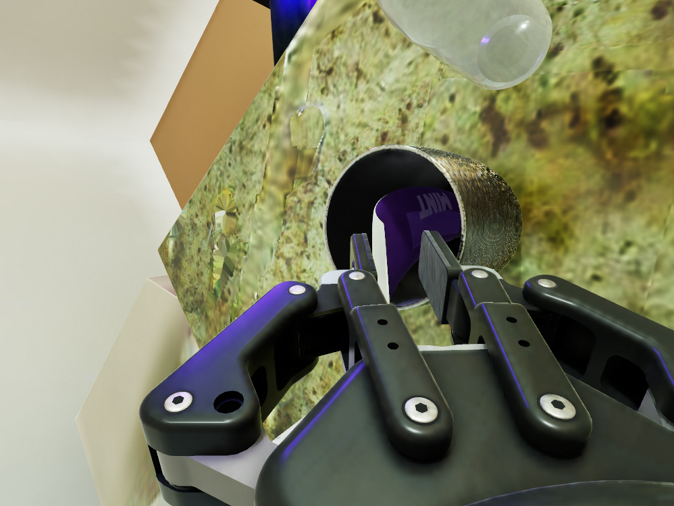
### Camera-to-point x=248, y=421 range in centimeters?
7.9

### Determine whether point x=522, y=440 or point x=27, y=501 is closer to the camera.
point x=522, y=440

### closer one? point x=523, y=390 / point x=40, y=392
point x=523, y=390

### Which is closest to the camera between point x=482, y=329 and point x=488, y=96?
point x=482, y=329

